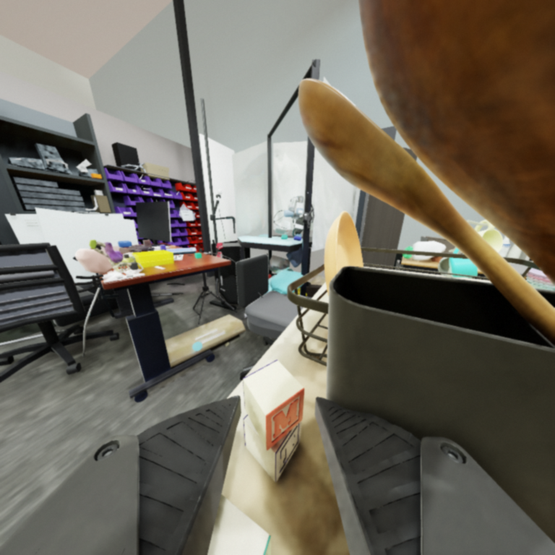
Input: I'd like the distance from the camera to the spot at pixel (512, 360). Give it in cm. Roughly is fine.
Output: 5
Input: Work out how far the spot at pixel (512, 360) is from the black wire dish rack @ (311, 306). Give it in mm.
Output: 104
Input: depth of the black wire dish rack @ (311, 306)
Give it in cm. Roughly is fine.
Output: 15
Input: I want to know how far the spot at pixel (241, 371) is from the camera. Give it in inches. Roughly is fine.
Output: 49
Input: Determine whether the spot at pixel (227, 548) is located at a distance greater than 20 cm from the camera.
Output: Nope.
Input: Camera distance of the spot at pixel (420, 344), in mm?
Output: 64
